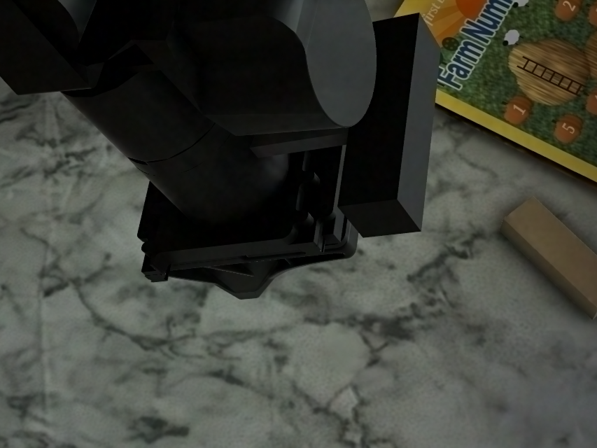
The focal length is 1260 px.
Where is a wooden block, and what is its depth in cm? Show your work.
Location: (586, 278)
Edge pixels: (544, 274), (578, 238)
Span in pixels = √((578 − 544)² + (274 − 238)²) = 50 px
Physical span ≈ 2.8 cm
Depth = focal length × physical span / span in pixels = 1260 × 2.8 / 50 = 70.6 cm
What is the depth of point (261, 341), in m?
0.71
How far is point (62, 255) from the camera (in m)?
0.74
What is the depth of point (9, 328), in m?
0.72
